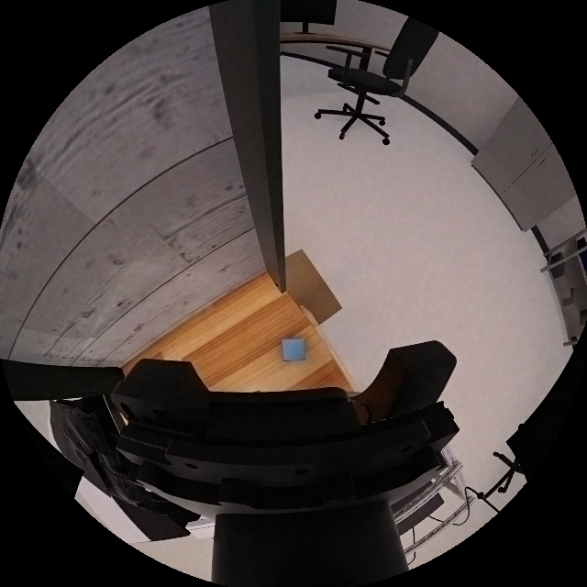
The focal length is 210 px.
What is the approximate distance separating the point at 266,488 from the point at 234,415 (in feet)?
0.061

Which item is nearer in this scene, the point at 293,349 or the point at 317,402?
the point at 317,402

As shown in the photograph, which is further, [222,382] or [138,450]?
[222,382]

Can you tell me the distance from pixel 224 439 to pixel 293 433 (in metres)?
0.013

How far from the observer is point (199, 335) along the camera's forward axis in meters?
0.289

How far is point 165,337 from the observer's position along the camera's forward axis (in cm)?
28.6

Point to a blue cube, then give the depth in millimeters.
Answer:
(289, 349), 259 millimeters

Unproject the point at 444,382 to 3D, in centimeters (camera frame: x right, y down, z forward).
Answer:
(4.6, 2.7, 4.7)

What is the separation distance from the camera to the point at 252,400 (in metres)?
0.037

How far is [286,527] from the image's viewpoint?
0.078 feet

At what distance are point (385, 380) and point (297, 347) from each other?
0.212m

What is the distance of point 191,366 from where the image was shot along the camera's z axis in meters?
0.050

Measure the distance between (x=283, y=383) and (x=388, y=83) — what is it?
178.2cm

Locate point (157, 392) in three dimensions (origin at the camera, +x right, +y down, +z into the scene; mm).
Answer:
(-31, 23, 36)

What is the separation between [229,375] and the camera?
27.5cm

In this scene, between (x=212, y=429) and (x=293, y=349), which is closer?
(x=212, y=429)

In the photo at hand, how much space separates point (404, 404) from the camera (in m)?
0.048

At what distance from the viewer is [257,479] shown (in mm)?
27
